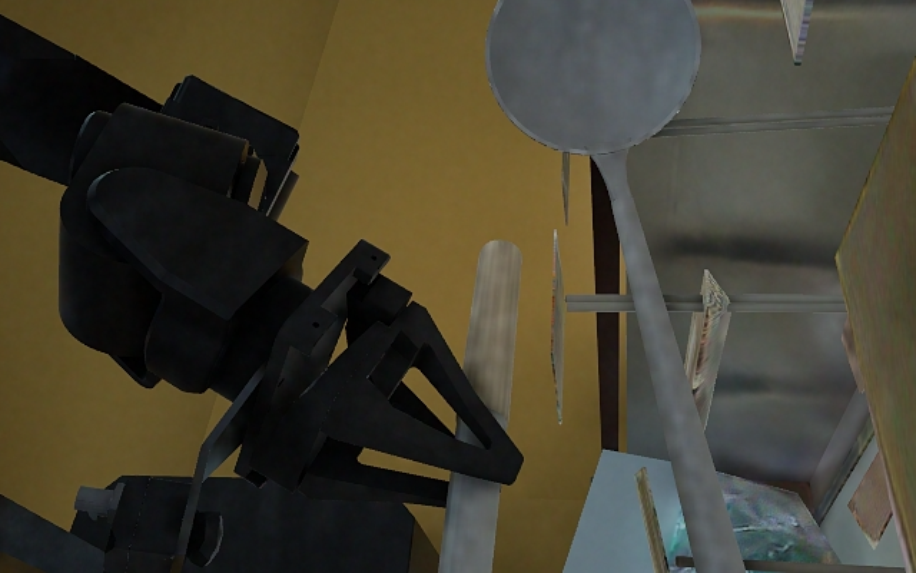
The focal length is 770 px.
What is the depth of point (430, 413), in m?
0.341
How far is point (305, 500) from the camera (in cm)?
126.6
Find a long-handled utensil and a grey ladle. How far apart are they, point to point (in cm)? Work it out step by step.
Long-handled utensil: at (487, 367), depth ≈ 34.0 cm
Grey ladle: at (614, 62), depth ≈ 48.8 cm
Difference in the image plane ≈ 19.8 cm
Depth difference = 48.8 − 34.0 = 14.8 cm
Distance = √(difference in the image plane² + depth difference²) = √(19.8² + 14.8²) = 24.7 cm
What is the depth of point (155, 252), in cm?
28.2
